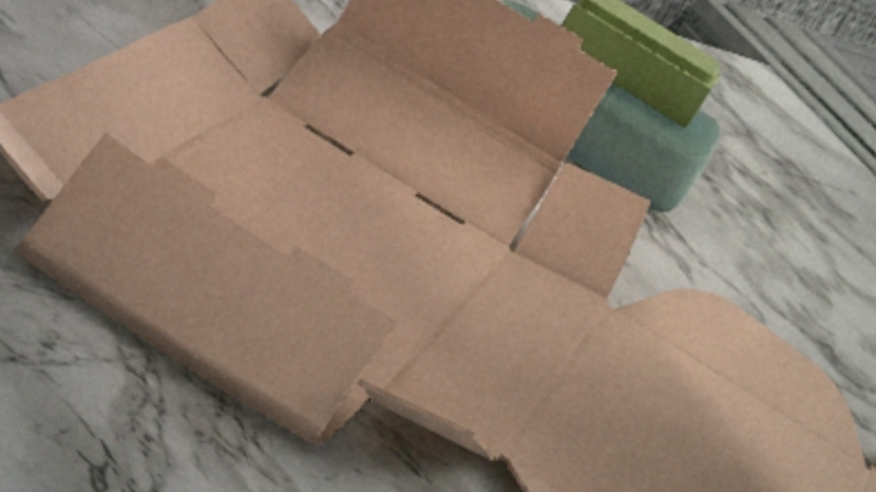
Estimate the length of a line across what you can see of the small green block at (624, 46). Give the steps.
Physical size ≈ 6.3 cm
Opposite edges: (568, 11), (705, 97)
Apparent size = √((705 − 568)² + (97 − 11)²) = 162 px
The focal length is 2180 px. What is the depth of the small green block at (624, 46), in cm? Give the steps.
Distance = focal length × physical size ÷ apparent size = 2180 × 6.3 ÷ 162 = 84.8 cm
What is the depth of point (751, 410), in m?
0.711
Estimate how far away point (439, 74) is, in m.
0.773
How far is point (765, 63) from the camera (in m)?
1.119
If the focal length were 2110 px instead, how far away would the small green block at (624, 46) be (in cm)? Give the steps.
Distance = focal length × physical size ÷ apparent size = 2110 × 6.3 ÷ 162 = 82.1 cm
